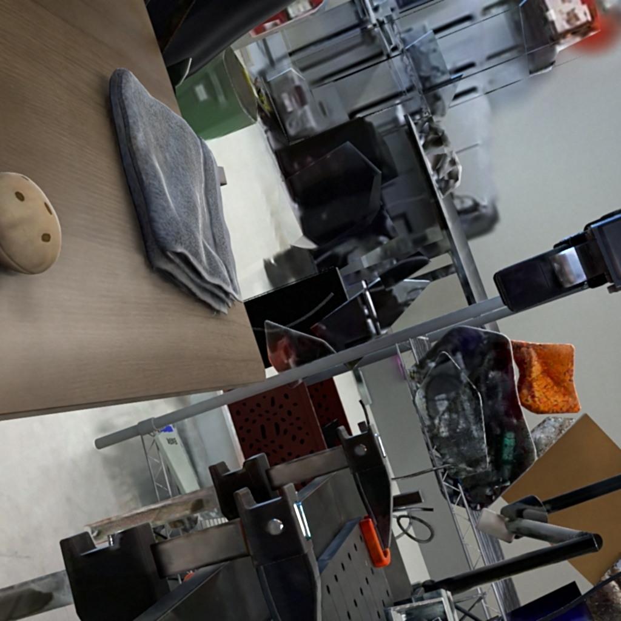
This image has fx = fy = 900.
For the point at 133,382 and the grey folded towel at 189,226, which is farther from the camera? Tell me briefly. The grey folded towel at 189,226 is the farther one.
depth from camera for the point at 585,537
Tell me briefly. It's about 0.817 m away.
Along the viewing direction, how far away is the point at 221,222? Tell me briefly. The camera is 0.817 m from the point at 221,222.
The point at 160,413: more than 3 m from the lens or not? no
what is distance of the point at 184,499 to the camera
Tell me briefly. Close to 0.725 m.
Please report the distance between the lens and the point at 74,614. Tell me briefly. It's 1.692 m away.
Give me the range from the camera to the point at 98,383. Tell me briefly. About 0.530 m from the camera.
